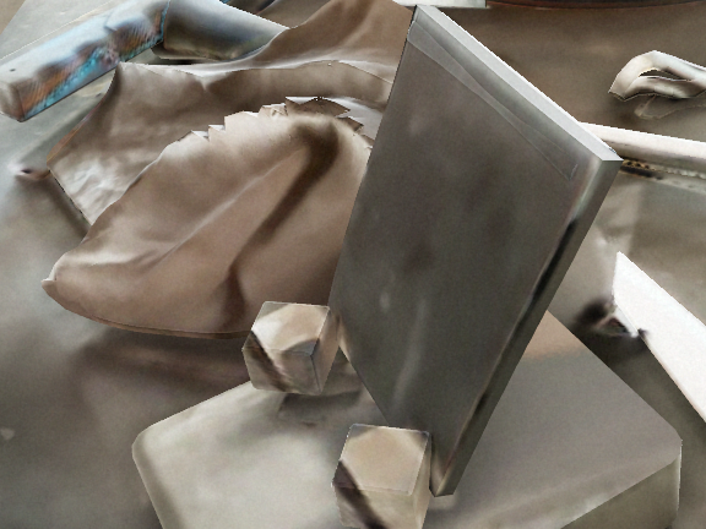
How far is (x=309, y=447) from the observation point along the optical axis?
0.764ft

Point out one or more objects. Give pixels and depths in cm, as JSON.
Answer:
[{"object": "dark metal stand", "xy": [439, 236], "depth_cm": 20.2}]

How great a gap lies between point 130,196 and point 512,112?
14.1 centimetres

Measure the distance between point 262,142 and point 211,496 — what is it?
4.41 inches

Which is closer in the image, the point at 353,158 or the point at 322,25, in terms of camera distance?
the point at 353,158

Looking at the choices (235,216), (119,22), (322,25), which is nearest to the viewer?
(235,216)

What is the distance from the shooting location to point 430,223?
0.671ft

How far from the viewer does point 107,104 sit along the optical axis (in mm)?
370

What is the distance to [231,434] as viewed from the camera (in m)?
0.24

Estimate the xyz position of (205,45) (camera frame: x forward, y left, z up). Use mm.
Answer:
(386, 50, 75)

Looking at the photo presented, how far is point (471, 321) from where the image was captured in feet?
0.63

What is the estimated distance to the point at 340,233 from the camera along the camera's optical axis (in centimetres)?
27.4

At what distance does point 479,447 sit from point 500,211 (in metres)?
0.06

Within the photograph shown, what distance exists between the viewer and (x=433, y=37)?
20.6 centimetres

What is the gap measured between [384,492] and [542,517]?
36 millimetres

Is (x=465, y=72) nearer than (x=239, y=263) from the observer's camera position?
Yes

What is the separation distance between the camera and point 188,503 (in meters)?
0.23

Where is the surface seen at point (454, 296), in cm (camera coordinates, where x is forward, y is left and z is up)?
(19.7, -1.8, -0.6)
